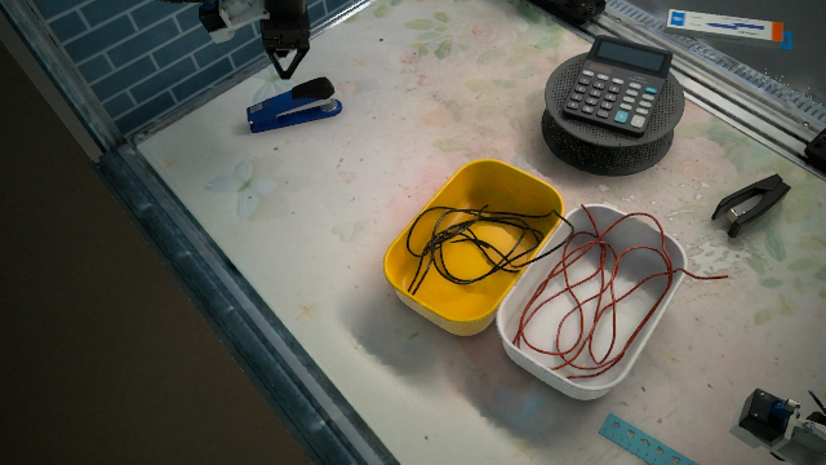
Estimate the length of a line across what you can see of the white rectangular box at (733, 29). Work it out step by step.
Actual size ≈ 20.7 cm
Edges: (666, 21), (792, 37)
Size in pixels = √((792 − 666)² + (37 − 21)²) = 127 px
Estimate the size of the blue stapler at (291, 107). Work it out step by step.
Actual size ≈ 14.6 cm
Edges: (248, 122), (334, 94)
Size in pixels = √((334 − 248)² + (122 − 94)²) = 90 px
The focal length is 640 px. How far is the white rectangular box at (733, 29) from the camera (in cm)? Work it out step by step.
Distance from the camera = focal length × actual size / size in pixels = 640 × 20.7 / 127 = 104.3 cm
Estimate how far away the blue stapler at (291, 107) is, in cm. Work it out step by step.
Distance from the camera = focal length × actual size / size in pixels = 640 × 14.6 / 90 = 103.8 cm
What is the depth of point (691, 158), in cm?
95.2
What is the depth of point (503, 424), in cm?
75.6
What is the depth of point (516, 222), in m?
0.909
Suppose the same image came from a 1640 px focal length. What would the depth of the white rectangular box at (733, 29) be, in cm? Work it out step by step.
Distance from the camera = focal length × actual size / size in pixels = 1640 × 20.7 / 127 = 267.3 cm
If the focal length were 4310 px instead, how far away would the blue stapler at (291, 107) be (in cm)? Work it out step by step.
Distance from the camera = focal length × actual size / size in pixels = 4310 × 14.6 / 90 = 699.2 cm
